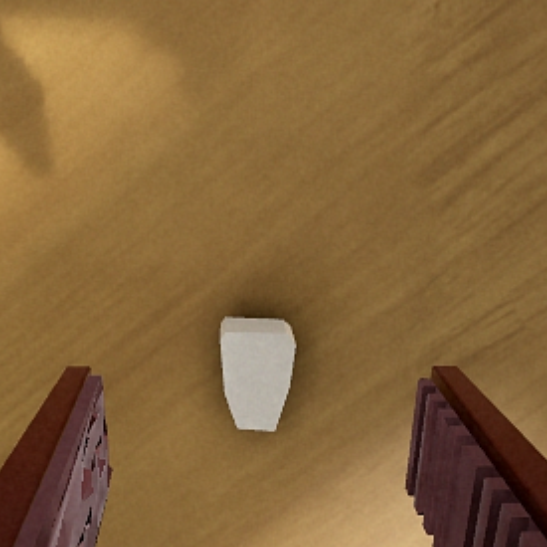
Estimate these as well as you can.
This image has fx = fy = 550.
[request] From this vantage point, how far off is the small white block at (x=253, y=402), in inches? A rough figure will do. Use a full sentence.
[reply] In camera coordinates, the small white block at (x=253, y=402) has a depth of 6 inches.
